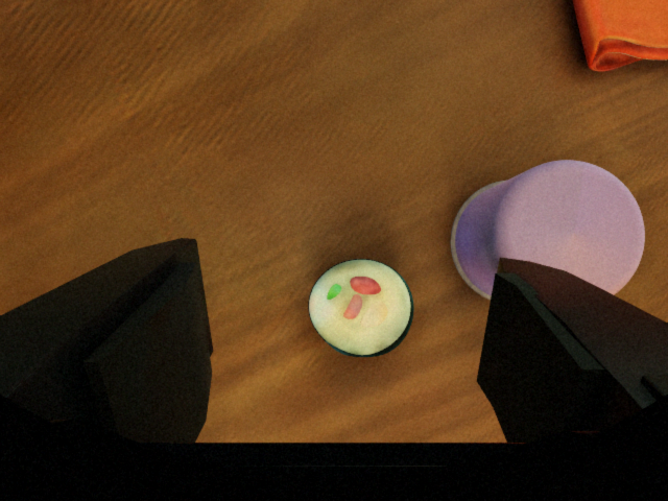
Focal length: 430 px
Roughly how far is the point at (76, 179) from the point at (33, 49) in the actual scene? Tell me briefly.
Around 5.7 centimeters, point to point.
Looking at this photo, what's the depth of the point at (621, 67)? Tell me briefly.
About 17.5 centimeters from the camera.
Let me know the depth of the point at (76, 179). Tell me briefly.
17.5 centimeters, roughly.
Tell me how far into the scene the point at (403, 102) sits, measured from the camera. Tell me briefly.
17.5 centimeters, roughly.
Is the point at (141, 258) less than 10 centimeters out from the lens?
Yep.
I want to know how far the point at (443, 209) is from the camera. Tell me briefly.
17.3 centimeters from the camera.
